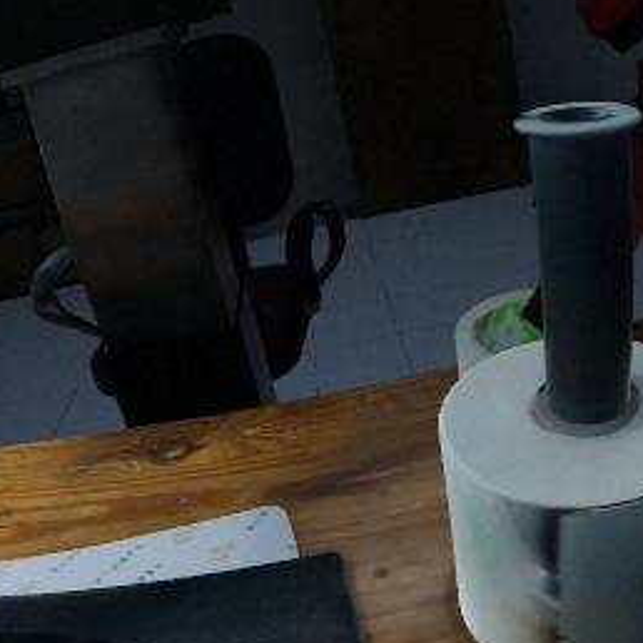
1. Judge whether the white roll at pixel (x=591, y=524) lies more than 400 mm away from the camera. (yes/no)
no
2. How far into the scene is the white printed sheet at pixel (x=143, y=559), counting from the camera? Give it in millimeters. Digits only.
336
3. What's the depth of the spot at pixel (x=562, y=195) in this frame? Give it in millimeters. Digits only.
177
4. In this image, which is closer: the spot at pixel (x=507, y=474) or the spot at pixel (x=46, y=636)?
spot at pixel (x=46, y=636)
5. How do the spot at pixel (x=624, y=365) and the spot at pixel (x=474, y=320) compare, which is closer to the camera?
spot at pixel (x=624, y=365)
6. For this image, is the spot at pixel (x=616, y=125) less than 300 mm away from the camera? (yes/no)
yes
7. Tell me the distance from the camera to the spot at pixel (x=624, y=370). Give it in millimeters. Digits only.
202
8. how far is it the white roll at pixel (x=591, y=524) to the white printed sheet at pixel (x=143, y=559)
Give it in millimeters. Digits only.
250
